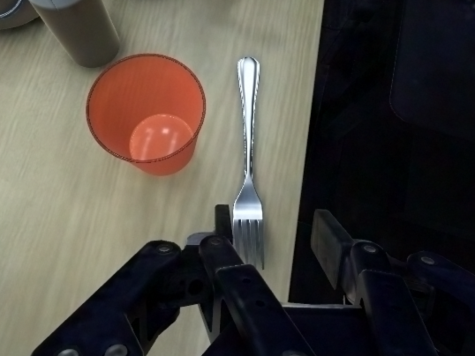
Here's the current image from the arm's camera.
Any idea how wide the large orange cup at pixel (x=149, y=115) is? Looks like 3.0 in.
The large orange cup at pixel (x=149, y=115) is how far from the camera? The large orange cup at pixel (x=149, y=115) sits about 11.3 in away.
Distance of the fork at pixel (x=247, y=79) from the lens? Estimated at 11.8 in.
